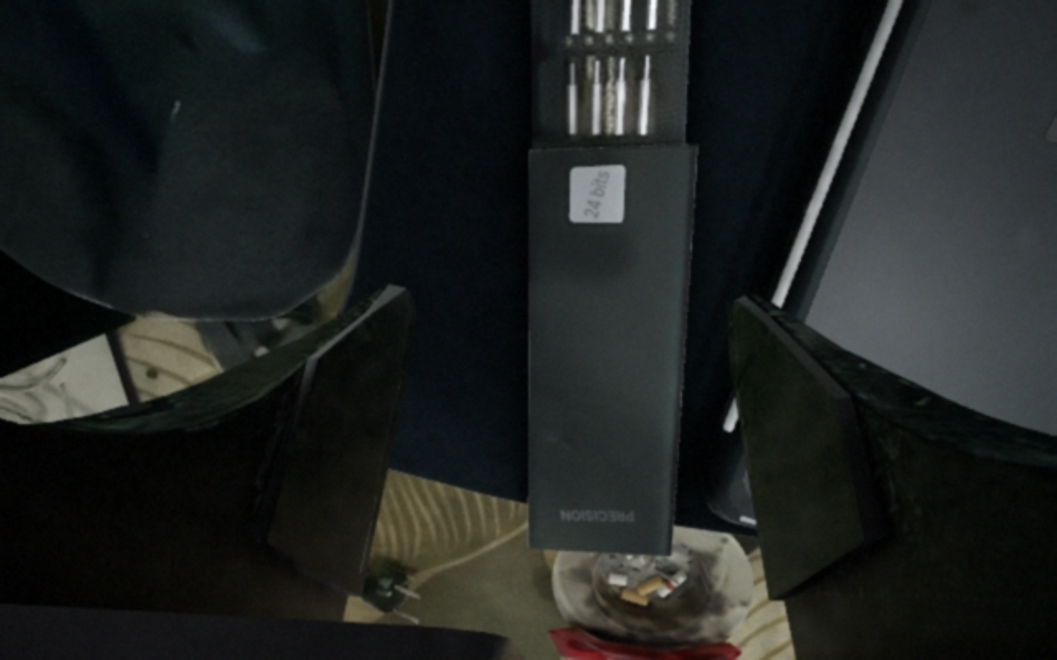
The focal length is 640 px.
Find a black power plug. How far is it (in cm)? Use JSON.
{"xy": [377, 588], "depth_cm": 50.5}
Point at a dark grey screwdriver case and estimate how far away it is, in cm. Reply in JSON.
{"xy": [621, 212], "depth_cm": 21.3}
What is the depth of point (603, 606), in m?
0.473
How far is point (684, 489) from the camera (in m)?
0.260
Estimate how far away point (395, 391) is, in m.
0.142
